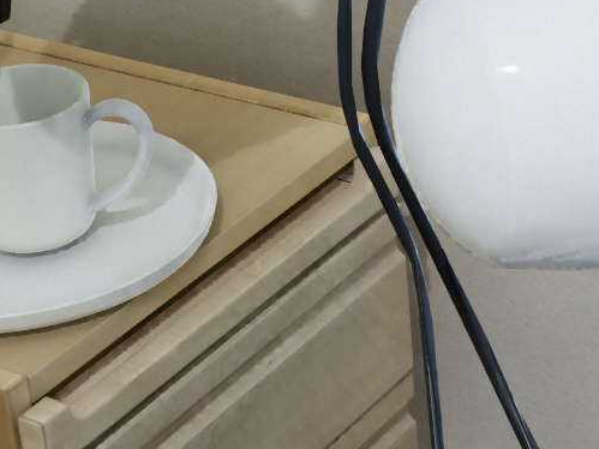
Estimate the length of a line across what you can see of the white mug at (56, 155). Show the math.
Actual size ≈ 11.7 cm
Opposite edges: (34, 63), (77, 237)
Size in pixels = √((77 − 34)² + (237 − 63)²) = 179 px
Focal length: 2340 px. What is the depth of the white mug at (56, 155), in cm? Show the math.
Distance = focal length × actual size / size in pixels = 2340 × 11.7 / 179 = 152.9 cm
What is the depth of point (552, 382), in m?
1.781
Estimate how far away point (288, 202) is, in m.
1.561
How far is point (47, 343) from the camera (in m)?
1.401
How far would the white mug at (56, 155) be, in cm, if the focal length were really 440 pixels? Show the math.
Distance = focal length × actual size / size in pixels = 440 × 11.7 / 179 = 28.8 cm
